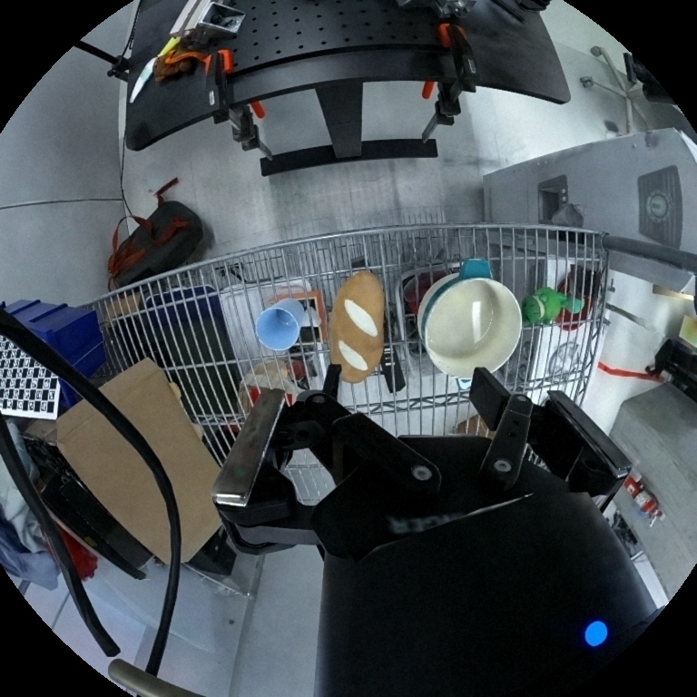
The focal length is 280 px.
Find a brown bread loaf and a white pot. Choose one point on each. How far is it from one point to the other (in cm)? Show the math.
Brown bread loaf: pixel (359, 320), depth ≈ 30.3 cm
White pot: pixel (455, 330), depth ≈ 35.8 cm
Gap in the image plane ≈ 13.0 cm
Depth gap = 35.8 - 30.3 = 5.5 cm
Distance = √(gap in the image plane² + depth gap²) = √(13.0² + 5.5²) = 14.1 cm
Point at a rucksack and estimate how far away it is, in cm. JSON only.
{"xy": [126, 266], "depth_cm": 77.3}
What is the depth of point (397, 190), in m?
0.911
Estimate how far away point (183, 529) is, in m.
0.390
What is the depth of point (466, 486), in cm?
7.1
